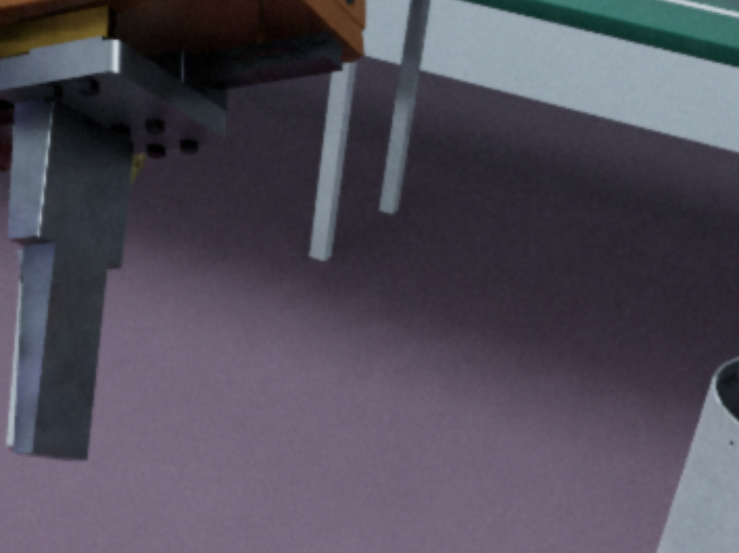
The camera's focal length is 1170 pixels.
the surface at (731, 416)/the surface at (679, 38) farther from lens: surface at (679, 38)
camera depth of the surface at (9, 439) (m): 0.22
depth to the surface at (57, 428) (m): 0.22
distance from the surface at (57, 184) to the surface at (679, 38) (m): 1.88
